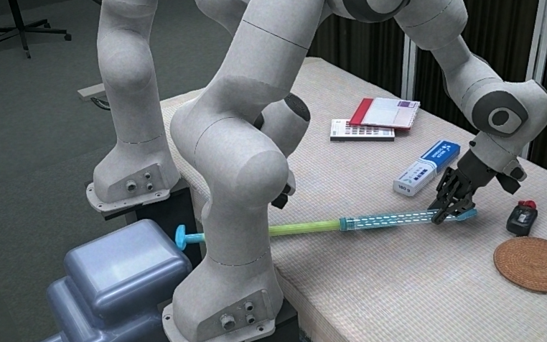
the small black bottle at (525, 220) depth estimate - 1.23 metres.
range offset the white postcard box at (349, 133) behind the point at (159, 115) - 0.21 metres.
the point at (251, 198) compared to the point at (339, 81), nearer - The point at (251, 198).
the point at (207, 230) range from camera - 1.00 metres.
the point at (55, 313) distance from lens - 1.25 metres.
